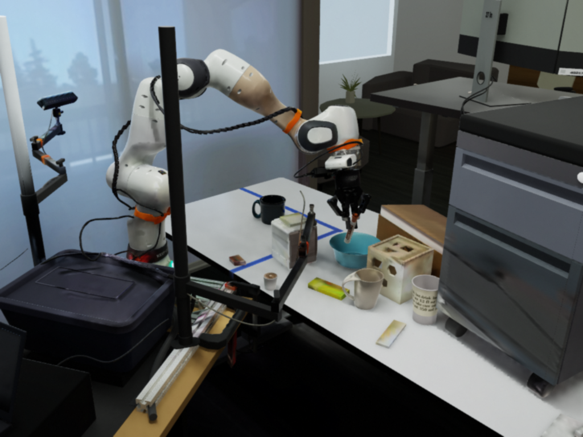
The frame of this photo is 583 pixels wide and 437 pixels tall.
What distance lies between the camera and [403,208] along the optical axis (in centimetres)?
202.5

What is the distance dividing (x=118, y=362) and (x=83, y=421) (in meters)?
0.159

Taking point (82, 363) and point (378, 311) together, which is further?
point (378, 311)

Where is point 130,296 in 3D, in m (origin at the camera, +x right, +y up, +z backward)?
(-0.407, -0.196, -1.427)

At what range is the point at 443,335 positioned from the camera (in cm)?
155.7

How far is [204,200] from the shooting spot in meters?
2.478

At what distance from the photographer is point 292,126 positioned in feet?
5.582

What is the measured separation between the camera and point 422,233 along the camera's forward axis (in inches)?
71.95

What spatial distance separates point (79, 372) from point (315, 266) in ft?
2.919

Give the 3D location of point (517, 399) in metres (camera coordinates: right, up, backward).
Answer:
(0.528, -0.424, -1.322)

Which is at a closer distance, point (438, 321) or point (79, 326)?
point (79, 326)

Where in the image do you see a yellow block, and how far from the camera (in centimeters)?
(317, 287), 176.6 centimeters

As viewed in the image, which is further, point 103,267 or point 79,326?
point 103,267

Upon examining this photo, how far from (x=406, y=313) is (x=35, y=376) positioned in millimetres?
992

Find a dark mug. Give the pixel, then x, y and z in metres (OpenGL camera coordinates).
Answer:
(274,207), at (-0.065, 0.041, -2.199)

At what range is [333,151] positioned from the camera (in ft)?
5.301

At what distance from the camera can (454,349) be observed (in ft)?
4.921

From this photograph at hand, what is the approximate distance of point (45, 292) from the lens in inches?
56.46

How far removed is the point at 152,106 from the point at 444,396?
1.065 meters

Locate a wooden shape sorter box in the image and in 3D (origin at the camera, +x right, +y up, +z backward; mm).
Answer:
(391, 267), at (329, -161, -1848)
